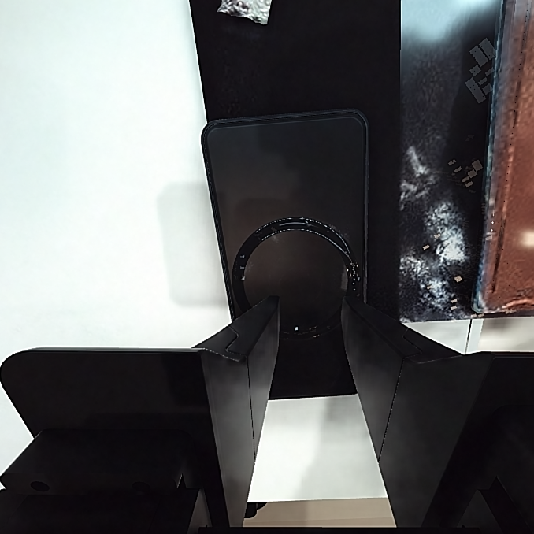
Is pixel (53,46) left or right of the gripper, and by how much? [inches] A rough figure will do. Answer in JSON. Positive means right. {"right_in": -4}
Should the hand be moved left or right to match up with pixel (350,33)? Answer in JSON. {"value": "right"}
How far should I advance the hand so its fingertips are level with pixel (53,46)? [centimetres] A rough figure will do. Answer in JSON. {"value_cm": 6}
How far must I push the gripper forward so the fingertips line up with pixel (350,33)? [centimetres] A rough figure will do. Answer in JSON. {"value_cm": 6}
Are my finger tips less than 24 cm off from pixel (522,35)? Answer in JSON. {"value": true}
